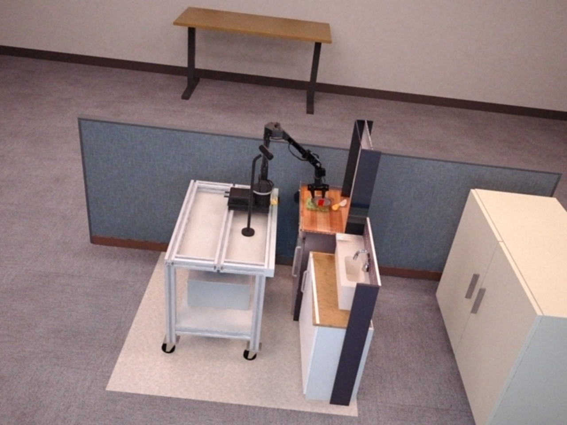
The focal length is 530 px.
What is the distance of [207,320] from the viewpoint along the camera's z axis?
7.631ft

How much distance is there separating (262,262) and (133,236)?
44.39 inches

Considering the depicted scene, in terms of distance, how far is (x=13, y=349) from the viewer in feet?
7.58

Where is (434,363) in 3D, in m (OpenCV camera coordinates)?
(0.710, 0.713, 2.504)

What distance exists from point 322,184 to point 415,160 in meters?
0.53

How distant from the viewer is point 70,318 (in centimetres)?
250.1

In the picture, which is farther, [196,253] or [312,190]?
[312,190]

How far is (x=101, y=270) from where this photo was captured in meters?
2.82

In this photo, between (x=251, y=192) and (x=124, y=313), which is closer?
(x=251, y=192)

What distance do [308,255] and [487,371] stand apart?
88.4 centimetres

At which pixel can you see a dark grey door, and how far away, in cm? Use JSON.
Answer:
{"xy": [299, 259], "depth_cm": 246.1}

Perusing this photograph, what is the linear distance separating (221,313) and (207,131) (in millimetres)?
900

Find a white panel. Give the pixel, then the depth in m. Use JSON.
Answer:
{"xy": [306, 360], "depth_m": 2.214}

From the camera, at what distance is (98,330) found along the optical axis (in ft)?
8.06

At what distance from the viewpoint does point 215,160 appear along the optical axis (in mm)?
2709

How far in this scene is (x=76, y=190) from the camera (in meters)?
3.48

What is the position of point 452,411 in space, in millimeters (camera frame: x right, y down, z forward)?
(727, 852, 2281)

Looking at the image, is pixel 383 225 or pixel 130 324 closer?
pixel 130 324

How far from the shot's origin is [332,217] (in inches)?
97.31
